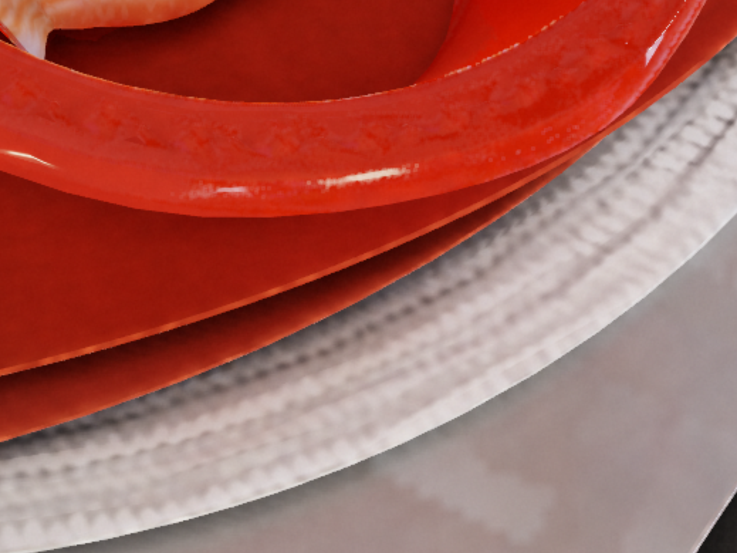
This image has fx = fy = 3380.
- What's the distance between the spot at [195, 276] and the spot at [645, 540] in m?
- 0.069 metres
- Camera distance of the spot at [342, 458] in m?
- 0.443 metres or so.
- Please report the distance between the lens and the spot at [195, 276]. In m, please.
- It's about 0.437 metres away.
- Is distance camera to the spot at [645, 540] smaller than 1.1 metres? Return a boolean.
- true
